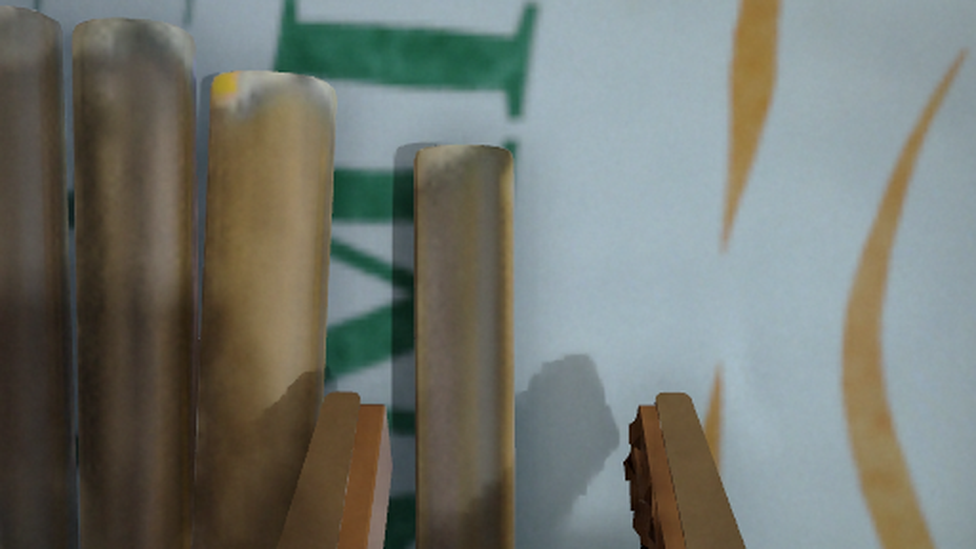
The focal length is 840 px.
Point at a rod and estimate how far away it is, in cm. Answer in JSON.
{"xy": [479, 487], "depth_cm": 11.0}
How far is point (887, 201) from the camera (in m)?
0.12
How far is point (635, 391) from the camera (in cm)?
12.1
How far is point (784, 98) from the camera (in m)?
0.12
